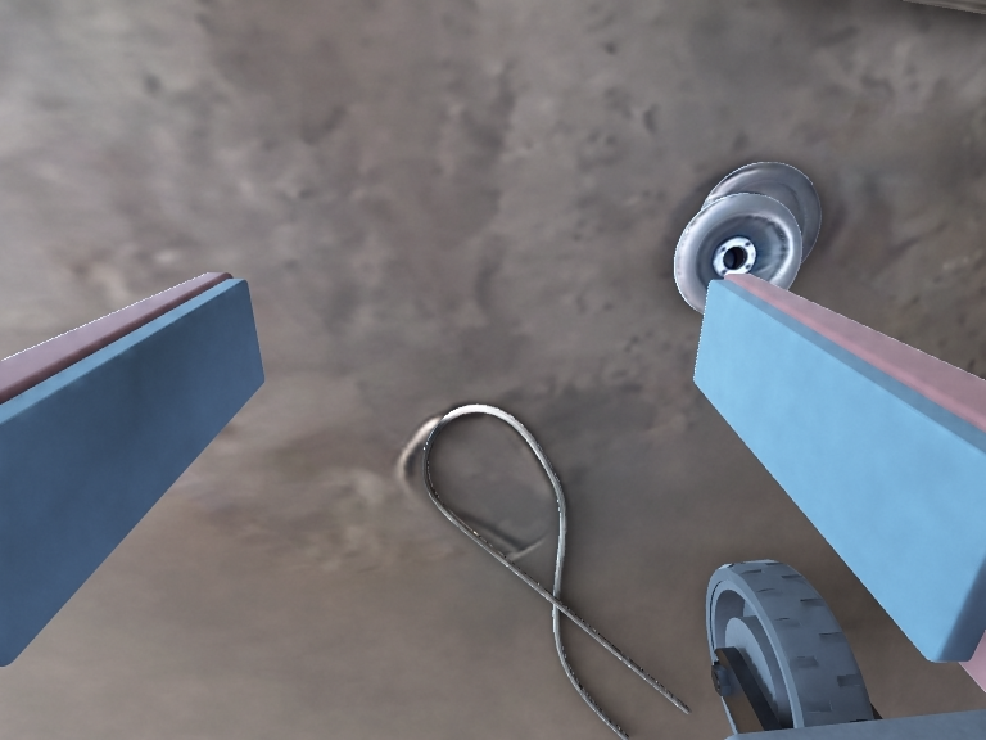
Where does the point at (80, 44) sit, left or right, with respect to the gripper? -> left
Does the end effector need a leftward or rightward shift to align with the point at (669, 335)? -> right
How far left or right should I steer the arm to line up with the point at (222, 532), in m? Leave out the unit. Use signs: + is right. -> -0.22
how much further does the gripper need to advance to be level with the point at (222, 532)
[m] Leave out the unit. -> 0.27
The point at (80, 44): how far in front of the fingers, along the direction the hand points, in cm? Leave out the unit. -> 28
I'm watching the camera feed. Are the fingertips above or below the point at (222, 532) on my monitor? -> above
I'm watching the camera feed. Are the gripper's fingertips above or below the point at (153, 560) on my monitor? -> above
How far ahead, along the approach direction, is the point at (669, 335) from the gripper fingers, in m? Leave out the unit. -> 0.28
